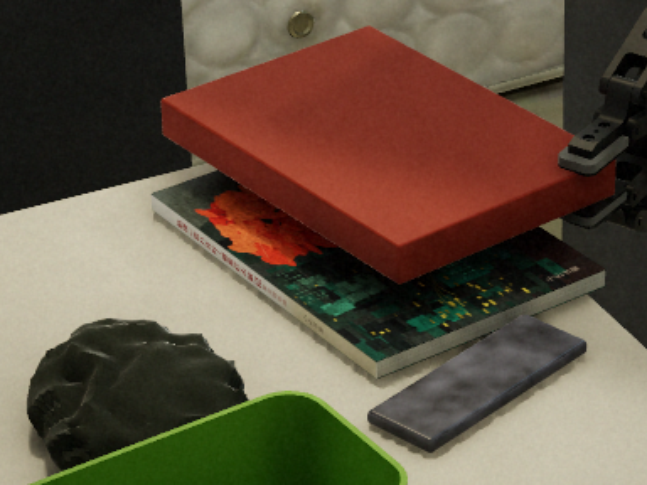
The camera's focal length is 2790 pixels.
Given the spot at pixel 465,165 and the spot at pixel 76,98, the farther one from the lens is the spot at pixel 76,98.
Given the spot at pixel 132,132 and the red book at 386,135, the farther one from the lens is the spot at pixel 132,132.
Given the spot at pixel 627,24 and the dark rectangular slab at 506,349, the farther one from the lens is the spot at pixel 627,24.
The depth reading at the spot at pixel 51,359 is 1.3 m.
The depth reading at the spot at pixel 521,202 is 1.4 m.
